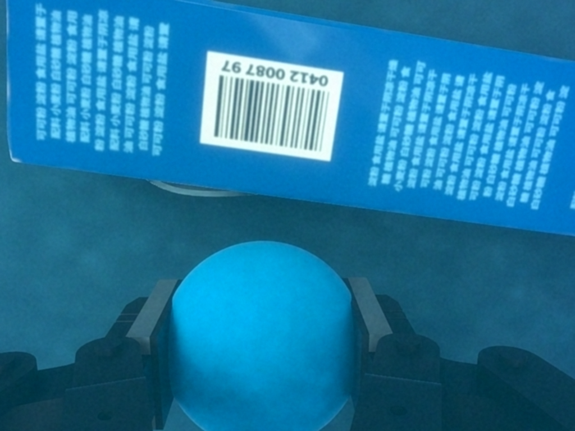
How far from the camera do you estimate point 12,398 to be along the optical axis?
0.097 metres

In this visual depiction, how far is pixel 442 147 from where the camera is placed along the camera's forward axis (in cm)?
14.9

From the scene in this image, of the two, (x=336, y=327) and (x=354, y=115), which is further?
(x=354, y=115)

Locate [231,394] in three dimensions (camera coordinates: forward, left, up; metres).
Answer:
(0.117, 0.012, -0.038)

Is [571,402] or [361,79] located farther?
[361,79]

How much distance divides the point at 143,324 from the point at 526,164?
108 mm

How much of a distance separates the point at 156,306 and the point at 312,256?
0.039 m

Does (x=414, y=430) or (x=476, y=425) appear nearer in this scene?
(x=414, y=430)

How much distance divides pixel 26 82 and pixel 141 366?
79mm

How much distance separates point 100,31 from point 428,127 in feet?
0.281

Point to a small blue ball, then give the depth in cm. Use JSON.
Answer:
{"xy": [233, 333], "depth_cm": 11.7}

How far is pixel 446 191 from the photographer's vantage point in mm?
153

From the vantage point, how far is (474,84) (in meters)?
0.145

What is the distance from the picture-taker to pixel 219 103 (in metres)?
0.142

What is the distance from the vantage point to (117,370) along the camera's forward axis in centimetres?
10.1

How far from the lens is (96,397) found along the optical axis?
8.4 centimetres

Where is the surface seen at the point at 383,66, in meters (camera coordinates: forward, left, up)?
(0.142, -0.024, 0.038)

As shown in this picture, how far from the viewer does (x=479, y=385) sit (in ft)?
0.341
